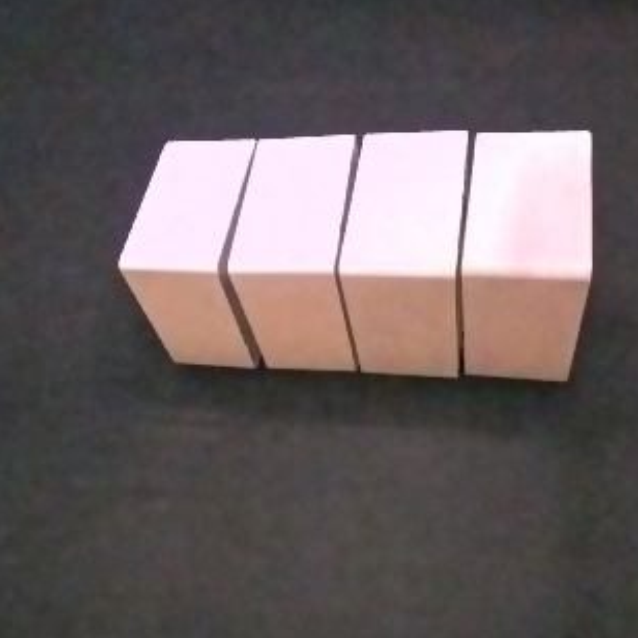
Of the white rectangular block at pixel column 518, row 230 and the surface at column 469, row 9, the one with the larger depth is the surface at column 469, row 9.
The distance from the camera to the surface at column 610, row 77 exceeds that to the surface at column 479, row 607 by 7.5cm.
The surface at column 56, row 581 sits 15.3cm from the camera.
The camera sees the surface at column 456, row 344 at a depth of 15.5cm.
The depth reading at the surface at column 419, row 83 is 22.6cm.
